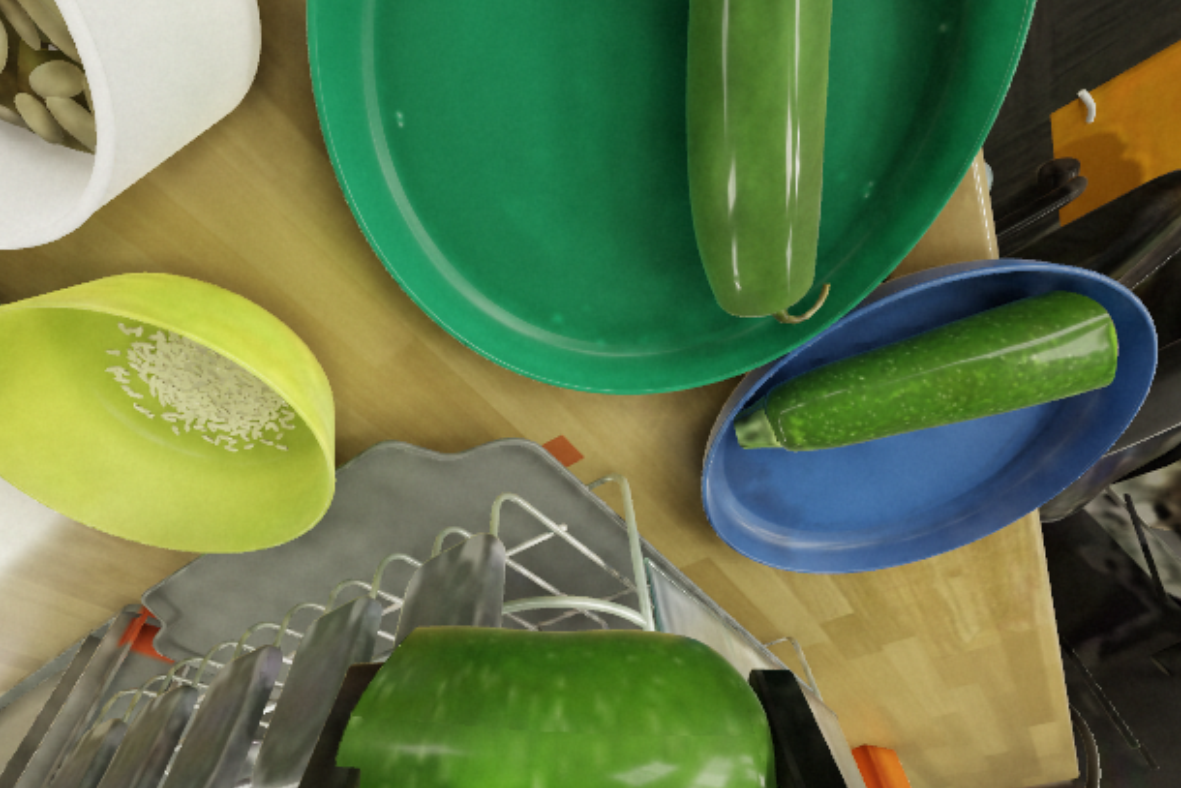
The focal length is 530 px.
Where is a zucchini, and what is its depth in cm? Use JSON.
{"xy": [897, 380], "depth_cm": 19.9}
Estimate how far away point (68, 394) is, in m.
0.209
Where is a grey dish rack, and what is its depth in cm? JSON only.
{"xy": [219, 783], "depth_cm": 18.1}
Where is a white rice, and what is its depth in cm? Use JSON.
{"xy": [215, 401], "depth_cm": 22.7}
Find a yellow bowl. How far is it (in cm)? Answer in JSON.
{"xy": [6, 370], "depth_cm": 18.4}
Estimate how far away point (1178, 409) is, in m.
0.402
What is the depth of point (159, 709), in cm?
24.1
